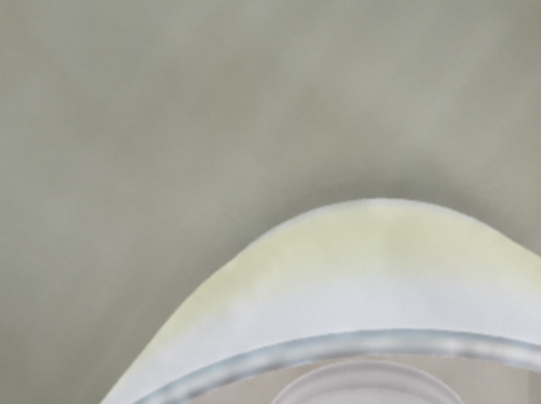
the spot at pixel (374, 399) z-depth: 9.6 centimeters
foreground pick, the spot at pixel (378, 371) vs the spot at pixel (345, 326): the spot at pixel (345, 326)
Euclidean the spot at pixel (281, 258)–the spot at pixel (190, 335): 2.1 centimeters
